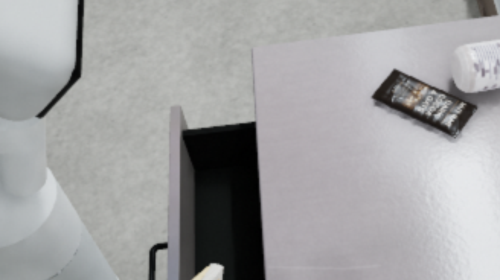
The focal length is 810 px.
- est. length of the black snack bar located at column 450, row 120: 13.0 cm.
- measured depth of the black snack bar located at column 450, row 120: 108.7 cm.
